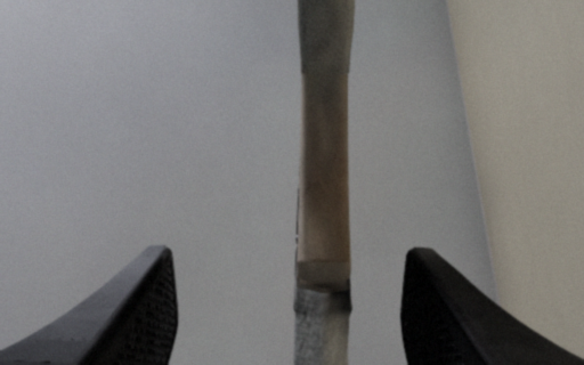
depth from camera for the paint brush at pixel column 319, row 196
Roughly 110 mm
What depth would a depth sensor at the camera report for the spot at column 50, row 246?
Roughly 550 mm
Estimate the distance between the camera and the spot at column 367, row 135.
Roughly 614 mm
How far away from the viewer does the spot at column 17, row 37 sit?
Roughly 701 mm
